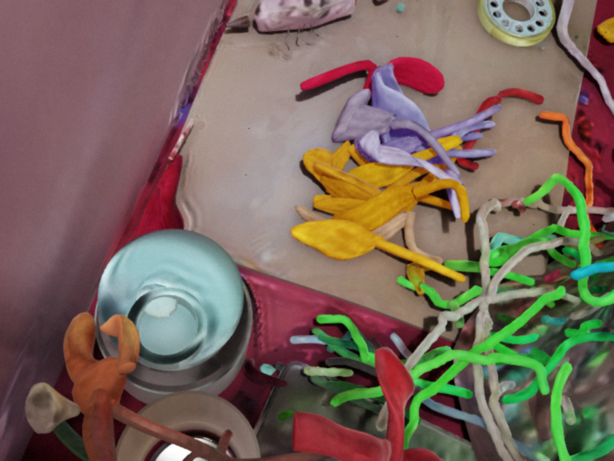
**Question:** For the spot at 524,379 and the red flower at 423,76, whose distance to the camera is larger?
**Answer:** the red flower at 423,76

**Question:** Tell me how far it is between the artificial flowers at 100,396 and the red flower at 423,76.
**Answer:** approx. 337 mm

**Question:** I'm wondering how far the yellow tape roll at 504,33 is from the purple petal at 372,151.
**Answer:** approx. 167 mm

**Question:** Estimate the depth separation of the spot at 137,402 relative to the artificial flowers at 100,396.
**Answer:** approx. 160 mm

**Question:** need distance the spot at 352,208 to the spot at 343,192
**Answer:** approx. 12 mm

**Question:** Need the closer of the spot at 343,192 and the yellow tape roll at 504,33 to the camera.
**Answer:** the spot at 343,192

